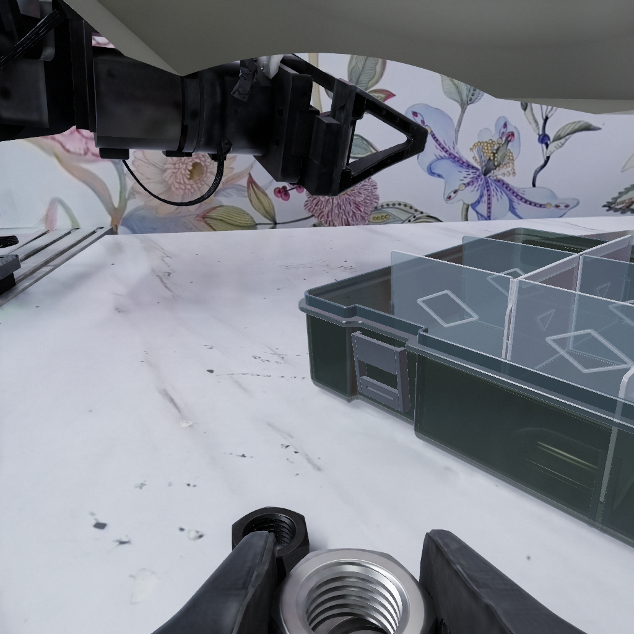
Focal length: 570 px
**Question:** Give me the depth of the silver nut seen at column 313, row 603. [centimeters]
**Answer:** 9.3

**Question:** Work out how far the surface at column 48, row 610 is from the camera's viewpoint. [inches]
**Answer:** 6.6

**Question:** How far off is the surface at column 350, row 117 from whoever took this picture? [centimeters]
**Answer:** 33.1

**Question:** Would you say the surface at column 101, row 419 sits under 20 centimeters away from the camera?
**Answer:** No

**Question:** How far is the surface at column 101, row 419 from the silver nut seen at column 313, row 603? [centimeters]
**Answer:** 20.3

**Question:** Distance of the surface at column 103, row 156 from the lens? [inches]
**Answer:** 13.7

